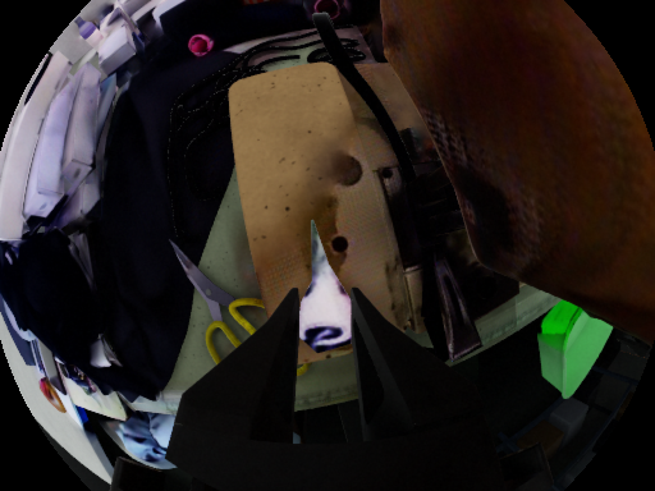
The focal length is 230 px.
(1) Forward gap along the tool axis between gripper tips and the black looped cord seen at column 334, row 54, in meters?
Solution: Still 0.049 m.
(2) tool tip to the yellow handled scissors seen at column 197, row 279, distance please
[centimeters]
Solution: approx 20.2 cm
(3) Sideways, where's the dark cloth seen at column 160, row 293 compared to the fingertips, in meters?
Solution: Roughly 0.208 m to the left for the dark cloth seen at column 160, row 293.
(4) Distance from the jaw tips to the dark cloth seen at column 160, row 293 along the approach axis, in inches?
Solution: 3.8 in forward.
